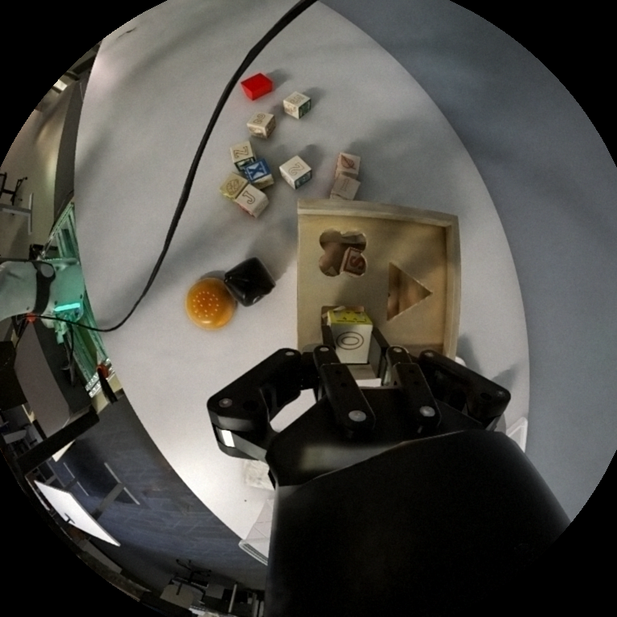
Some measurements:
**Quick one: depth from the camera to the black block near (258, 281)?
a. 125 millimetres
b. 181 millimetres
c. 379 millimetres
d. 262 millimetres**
d. 262 millimetres

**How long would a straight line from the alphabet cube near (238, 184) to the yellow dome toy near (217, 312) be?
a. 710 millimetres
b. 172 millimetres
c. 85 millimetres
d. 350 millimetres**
b. 172 millimetres

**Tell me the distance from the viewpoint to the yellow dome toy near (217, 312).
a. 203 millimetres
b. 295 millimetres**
b. 295 millimetres

